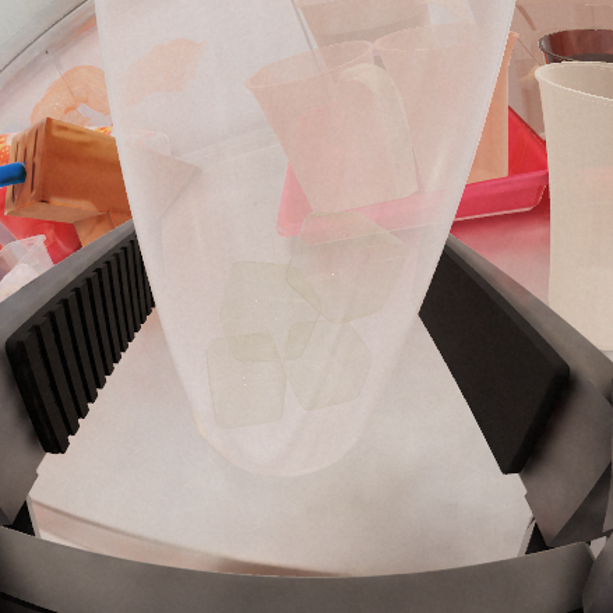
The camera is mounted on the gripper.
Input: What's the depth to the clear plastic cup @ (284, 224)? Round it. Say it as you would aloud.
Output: Two inches.
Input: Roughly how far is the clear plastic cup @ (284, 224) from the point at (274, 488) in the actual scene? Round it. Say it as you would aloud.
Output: Seven inches.
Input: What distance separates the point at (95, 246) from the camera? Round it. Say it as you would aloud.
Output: Three inches.
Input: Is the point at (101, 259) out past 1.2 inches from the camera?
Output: Yes.
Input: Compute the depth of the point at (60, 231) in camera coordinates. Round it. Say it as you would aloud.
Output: Eighteen inches.
